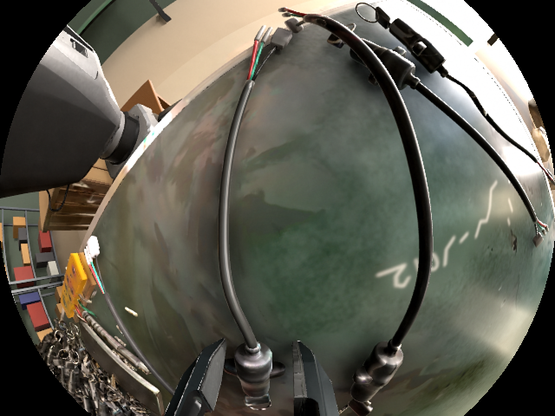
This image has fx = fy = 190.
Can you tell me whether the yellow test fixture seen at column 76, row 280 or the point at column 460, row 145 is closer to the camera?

point at column 460, row 145

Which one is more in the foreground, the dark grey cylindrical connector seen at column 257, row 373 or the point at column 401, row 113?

point at column 401, row 113

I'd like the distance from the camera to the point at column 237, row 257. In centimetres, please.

11.7

